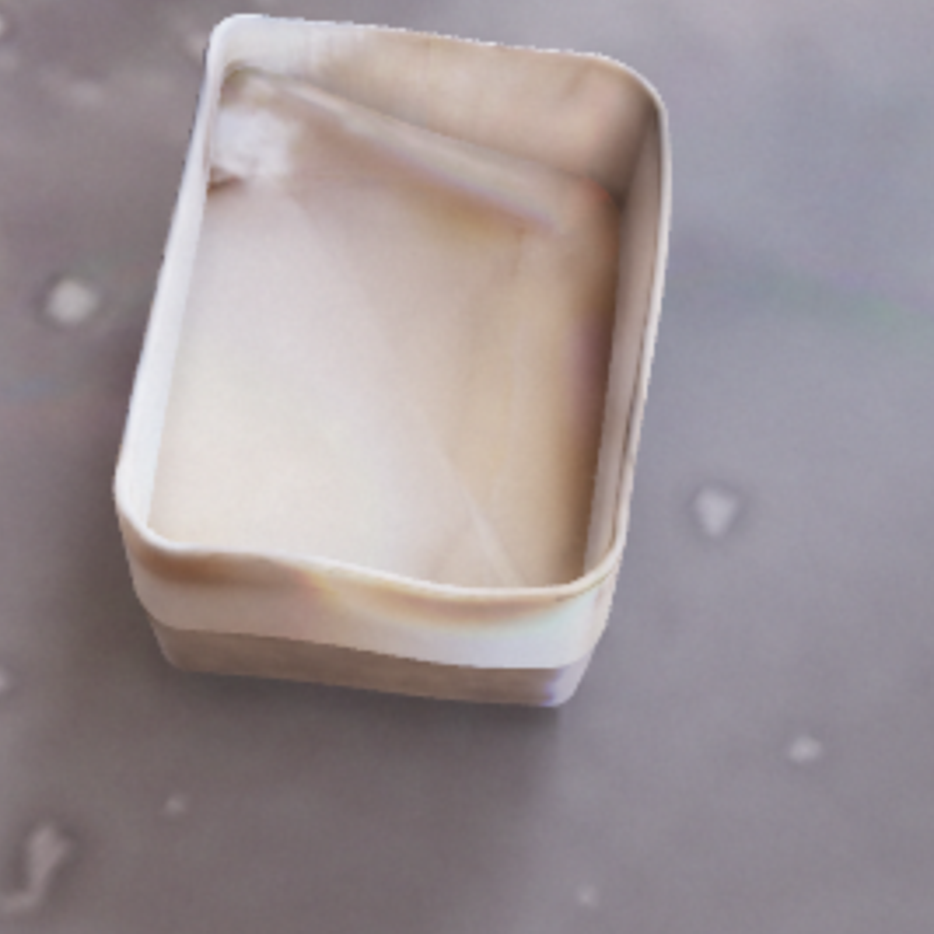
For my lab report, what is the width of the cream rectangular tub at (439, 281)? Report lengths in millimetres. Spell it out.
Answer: One hundred seventeen millimetres
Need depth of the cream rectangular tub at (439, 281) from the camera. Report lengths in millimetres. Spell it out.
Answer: Five hundred seventy-eight millimetres
